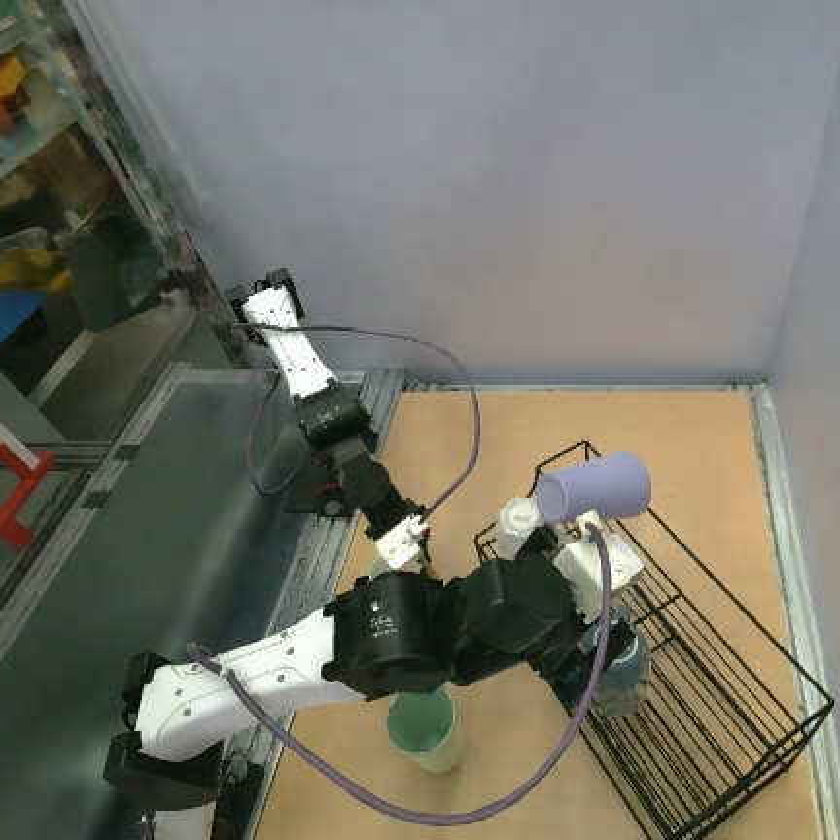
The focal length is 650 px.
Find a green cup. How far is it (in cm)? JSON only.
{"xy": [434, 732], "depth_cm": 90.0}
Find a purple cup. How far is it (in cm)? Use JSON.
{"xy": [595, 485], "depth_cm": 77.0}
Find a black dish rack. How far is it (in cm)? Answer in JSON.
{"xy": [710, 827], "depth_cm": 74.6}
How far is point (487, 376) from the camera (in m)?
1.398
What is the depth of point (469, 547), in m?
1.100
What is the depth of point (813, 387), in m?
0.990
